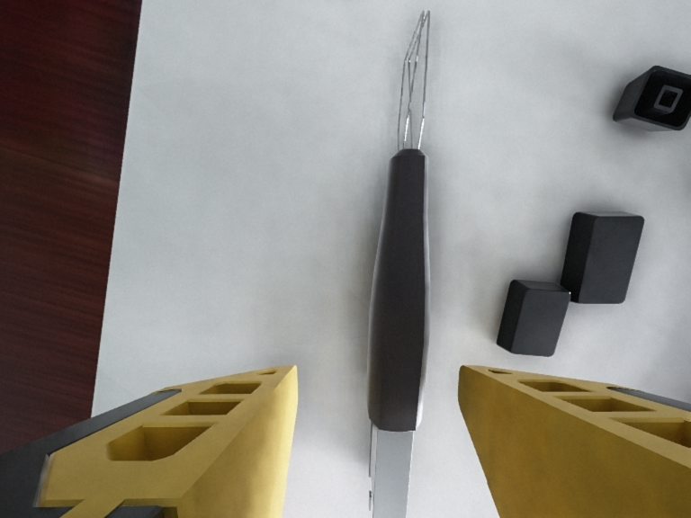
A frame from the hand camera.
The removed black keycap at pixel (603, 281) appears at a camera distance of 0.084 m.
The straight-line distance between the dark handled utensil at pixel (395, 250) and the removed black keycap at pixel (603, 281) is 0.075 m.
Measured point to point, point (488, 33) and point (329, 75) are 0.049 m apart.
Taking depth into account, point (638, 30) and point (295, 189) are 0.114 m apart.
